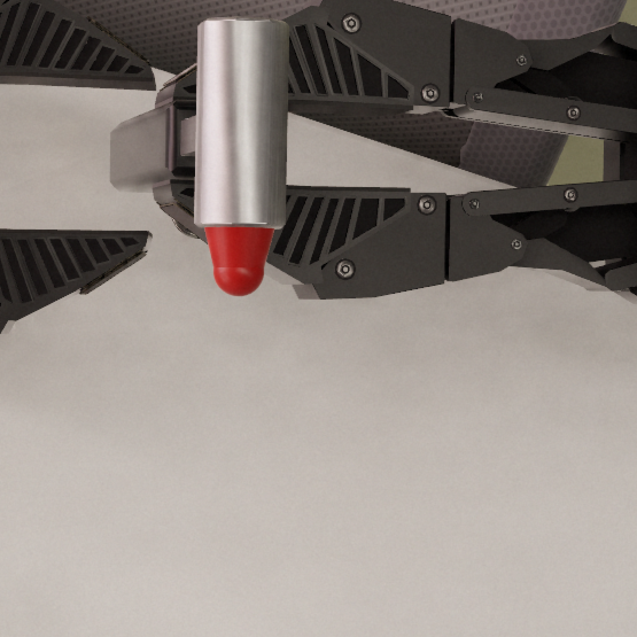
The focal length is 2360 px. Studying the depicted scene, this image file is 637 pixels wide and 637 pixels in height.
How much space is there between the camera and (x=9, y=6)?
0.66 metres

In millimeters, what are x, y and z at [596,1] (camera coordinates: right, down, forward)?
(91, -104, 781)

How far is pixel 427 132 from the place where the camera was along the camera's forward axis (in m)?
0.88

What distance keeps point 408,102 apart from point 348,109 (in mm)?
17

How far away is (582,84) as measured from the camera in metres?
0.64

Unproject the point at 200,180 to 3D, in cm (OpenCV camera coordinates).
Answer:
(-2.7, -3.2, 54.6)

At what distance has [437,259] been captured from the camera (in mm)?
623

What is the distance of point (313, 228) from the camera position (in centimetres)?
61.4

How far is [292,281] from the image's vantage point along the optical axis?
622mm

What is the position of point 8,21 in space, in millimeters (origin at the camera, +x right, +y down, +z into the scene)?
(-86, -83, 656)

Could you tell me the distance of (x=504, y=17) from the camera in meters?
0.81

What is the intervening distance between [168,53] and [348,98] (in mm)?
285

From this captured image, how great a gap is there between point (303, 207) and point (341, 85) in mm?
33

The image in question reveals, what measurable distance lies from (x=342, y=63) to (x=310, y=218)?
4.1 centimetres

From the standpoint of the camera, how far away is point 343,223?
24.32 inches

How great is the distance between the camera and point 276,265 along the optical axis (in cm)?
61.2

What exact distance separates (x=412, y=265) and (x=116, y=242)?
88 millimetres
